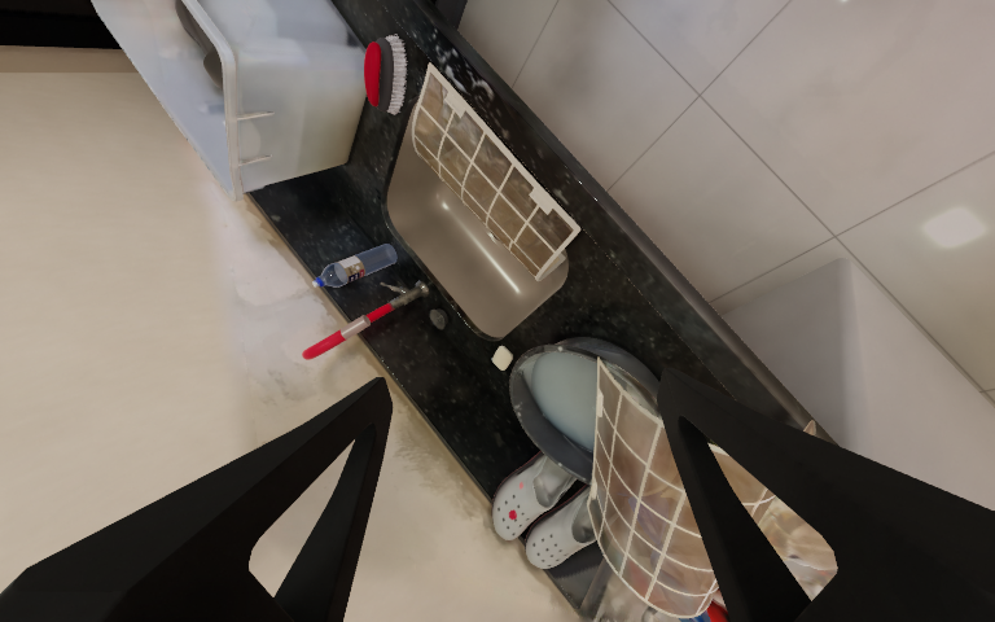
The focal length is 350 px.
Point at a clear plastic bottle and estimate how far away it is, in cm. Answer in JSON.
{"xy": [377, 259], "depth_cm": 92.4}
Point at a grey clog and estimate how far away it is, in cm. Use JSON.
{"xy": [524, 506], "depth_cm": 78.8}
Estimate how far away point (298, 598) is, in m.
0.083
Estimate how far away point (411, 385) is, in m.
0.880
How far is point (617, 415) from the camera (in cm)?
52.1
